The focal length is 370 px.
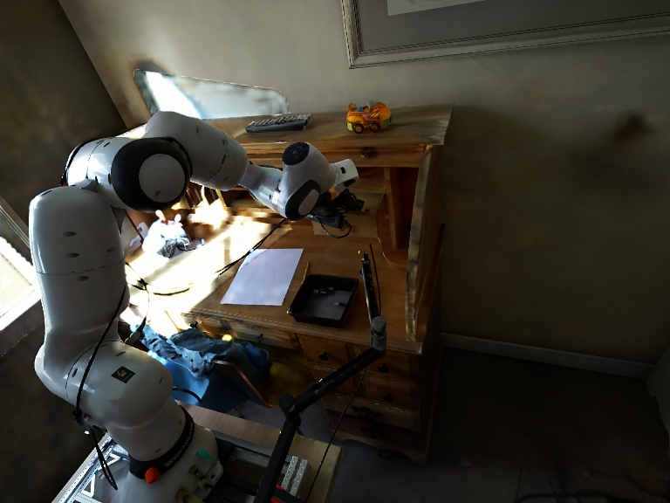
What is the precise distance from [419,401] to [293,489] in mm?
534

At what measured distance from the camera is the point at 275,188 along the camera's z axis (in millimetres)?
866

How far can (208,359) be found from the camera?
97.4cm

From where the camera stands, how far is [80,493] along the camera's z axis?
0.79m

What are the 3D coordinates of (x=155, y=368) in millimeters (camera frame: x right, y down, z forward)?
(-271, 177, 551)

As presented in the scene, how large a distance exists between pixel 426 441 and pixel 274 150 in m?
1.19

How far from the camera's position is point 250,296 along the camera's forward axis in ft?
3.92

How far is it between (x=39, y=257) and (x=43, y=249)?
0.01m

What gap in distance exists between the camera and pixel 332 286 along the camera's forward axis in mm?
1146

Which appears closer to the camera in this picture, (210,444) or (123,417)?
(123,417)

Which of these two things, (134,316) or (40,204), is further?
(134,316)

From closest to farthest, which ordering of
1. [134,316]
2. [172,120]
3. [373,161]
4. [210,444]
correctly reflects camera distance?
[172,120], [210,444], [373,161], [134,316]

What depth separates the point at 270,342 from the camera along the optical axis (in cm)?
118.3

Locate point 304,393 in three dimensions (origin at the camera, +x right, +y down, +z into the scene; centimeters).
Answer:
(-5.3, 25.0, 64.4)

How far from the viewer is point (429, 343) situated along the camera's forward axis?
1.28m

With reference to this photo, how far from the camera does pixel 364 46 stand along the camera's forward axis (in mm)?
1059

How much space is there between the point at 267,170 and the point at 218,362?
0.52m
